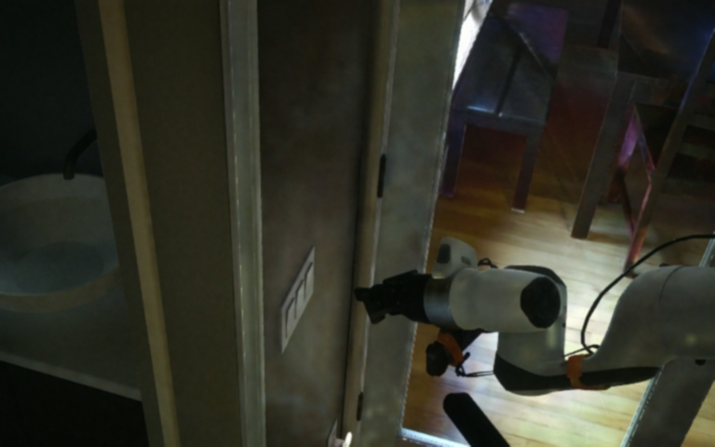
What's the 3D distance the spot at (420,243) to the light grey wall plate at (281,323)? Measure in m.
about 0.52 meters
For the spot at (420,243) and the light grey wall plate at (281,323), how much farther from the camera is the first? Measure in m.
about 0.44 meters
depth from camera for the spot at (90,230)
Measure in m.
about 1.83 meters
